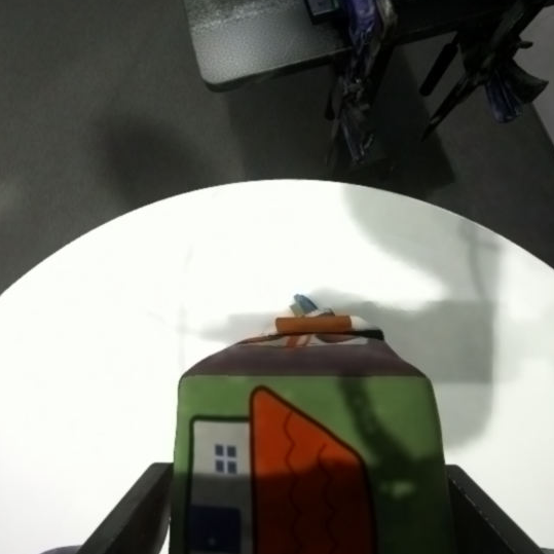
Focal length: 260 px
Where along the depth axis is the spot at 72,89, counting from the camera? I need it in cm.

~123.3 centimeters

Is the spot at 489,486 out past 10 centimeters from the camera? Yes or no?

yes

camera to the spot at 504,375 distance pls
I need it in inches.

~11.1 inches

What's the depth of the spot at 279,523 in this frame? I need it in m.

~0.071 meters

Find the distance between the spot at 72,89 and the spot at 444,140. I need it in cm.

~176.1 centimeters

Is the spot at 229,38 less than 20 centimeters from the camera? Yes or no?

no

